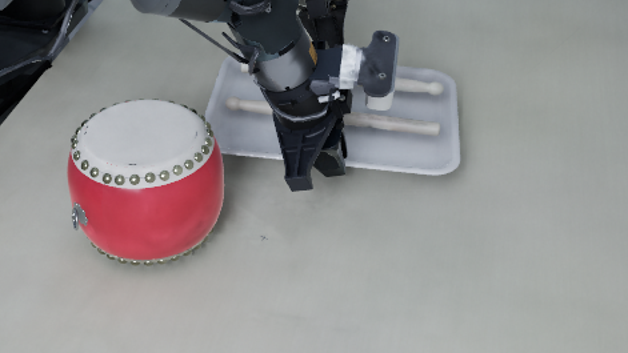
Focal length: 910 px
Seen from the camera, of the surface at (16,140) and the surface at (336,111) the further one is the surface at (16,140).
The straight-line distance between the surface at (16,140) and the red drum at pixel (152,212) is 0.275 m.
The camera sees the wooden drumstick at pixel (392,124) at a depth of 0.944 m.
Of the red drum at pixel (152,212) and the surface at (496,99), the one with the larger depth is the surface at (496,99).
